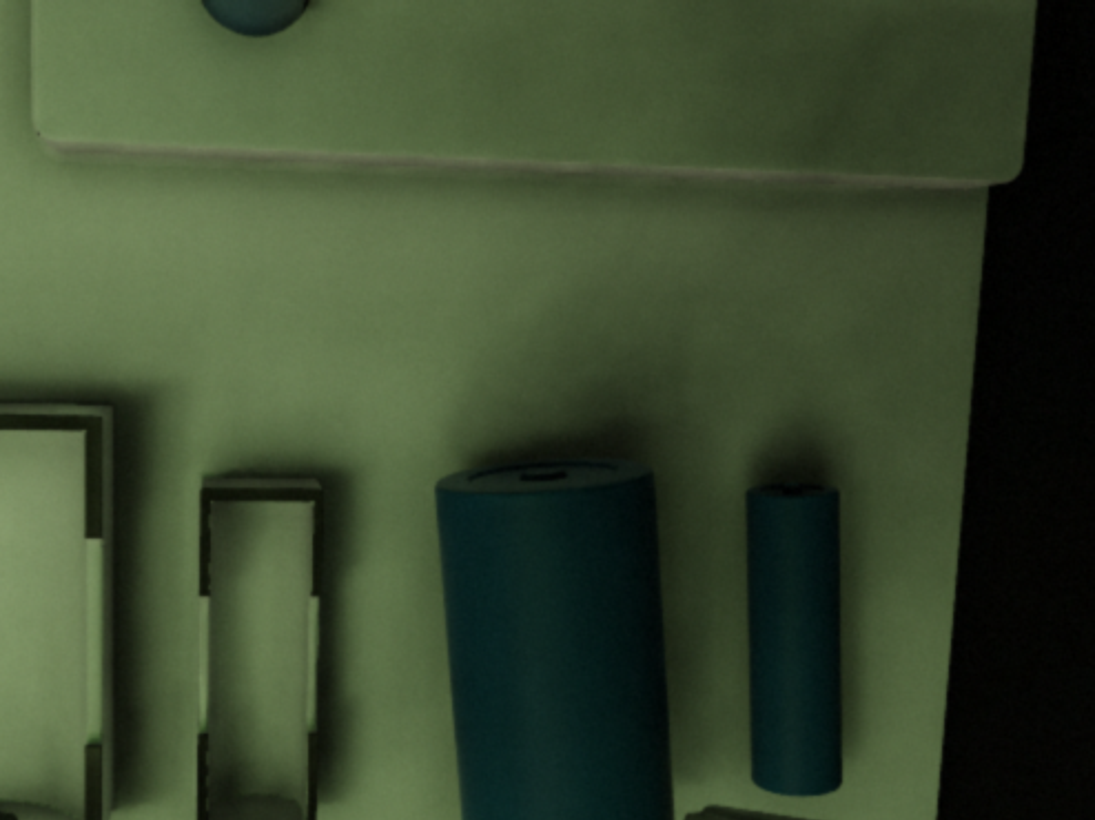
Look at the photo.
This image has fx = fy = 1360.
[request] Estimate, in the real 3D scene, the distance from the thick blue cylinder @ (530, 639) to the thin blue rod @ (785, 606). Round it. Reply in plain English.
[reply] 5 centimetres
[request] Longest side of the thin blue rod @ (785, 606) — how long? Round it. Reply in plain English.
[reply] 5 centimetres.
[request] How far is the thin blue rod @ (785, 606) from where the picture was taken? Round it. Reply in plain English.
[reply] Approximately 22 centimetres.
